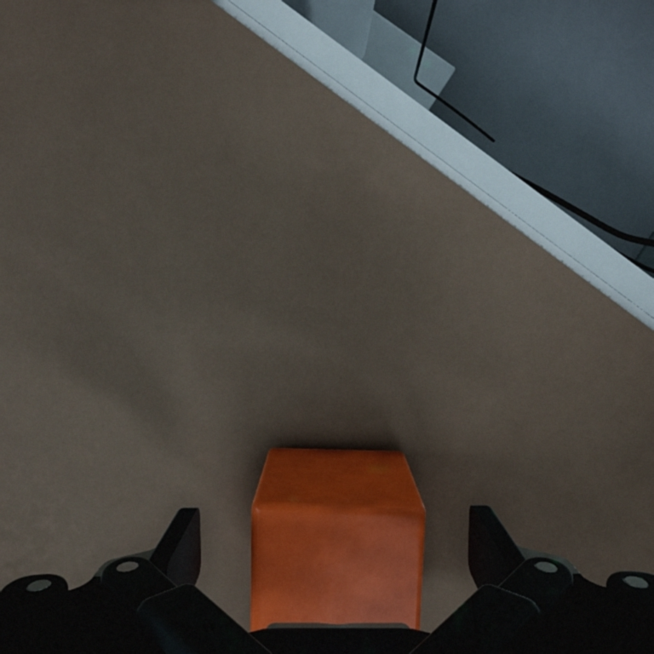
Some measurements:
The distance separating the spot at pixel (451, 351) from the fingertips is 71 mm.
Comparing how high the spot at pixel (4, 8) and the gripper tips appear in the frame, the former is higher.
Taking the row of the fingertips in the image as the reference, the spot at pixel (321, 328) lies above it.
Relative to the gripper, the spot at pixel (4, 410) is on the left.
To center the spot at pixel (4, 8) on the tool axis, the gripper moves 111 mm left and 171 mm up.
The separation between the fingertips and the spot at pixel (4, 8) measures 204 mm.
